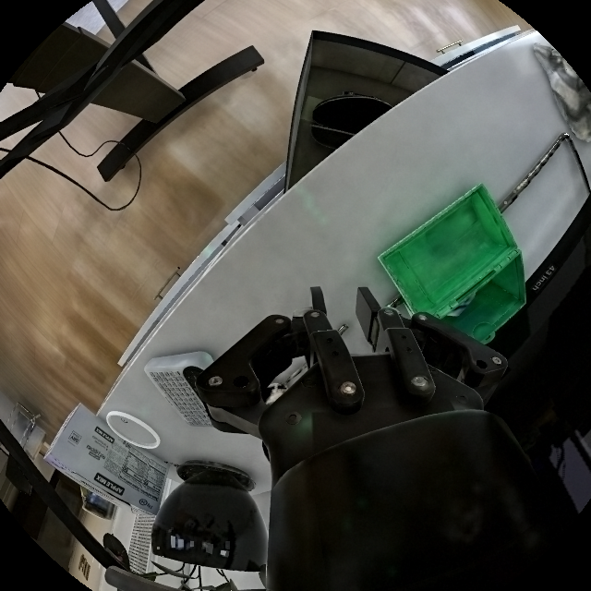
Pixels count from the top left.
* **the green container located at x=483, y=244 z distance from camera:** 21.5 centimetres
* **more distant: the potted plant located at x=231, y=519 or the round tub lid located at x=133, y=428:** the round tub lid
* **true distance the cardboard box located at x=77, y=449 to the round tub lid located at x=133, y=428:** 13.4 centimetres
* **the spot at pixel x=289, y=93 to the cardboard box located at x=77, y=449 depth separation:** 34.7 centimetres
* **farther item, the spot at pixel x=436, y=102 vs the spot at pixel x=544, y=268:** the spot at pixel x=544, y=268
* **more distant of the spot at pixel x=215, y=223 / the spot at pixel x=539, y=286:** the spot at pixel x=215, y=223
